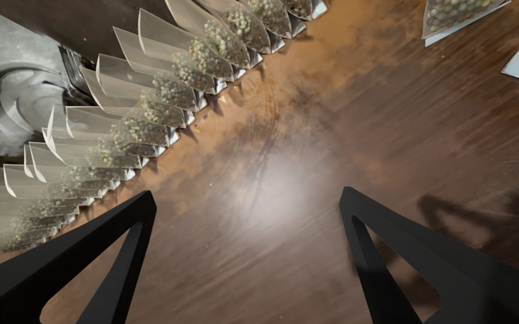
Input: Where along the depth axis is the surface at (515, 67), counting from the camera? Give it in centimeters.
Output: 21.5
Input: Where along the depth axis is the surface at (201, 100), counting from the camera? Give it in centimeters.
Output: 37.1
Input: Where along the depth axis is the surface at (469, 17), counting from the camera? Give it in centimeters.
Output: 22.7
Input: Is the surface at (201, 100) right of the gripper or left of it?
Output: left
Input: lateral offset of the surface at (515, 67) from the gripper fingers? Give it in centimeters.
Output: right by 26.7
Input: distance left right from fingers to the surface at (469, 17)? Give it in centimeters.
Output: right by 23.4
